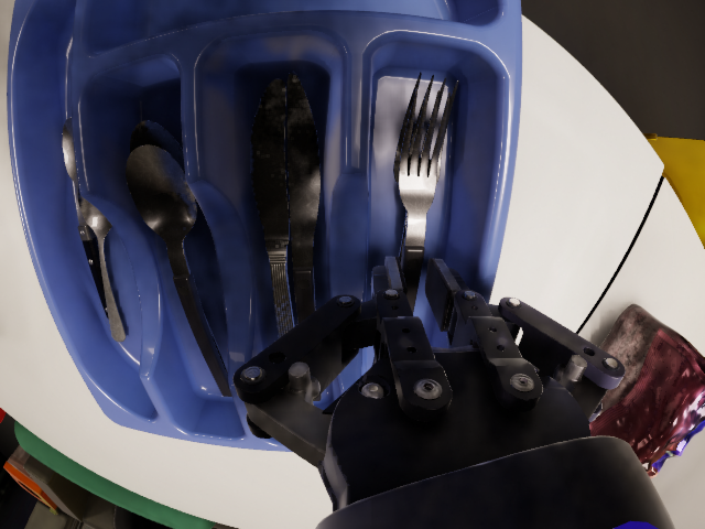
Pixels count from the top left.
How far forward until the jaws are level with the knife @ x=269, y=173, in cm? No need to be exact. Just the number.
1
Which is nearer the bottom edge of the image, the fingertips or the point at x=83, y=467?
the point at x=83, y=467
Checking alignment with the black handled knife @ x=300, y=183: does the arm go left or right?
left
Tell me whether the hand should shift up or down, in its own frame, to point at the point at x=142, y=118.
up
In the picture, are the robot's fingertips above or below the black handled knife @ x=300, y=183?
below
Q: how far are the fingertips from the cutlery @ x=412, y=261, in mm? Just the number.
7
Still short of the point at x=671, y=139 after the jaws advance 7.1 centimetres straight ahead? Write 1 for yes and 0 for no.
1
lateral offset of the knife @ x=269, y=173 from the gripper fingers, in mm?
left 77
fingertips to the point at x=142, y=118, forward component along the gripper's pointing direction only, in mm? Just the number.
8
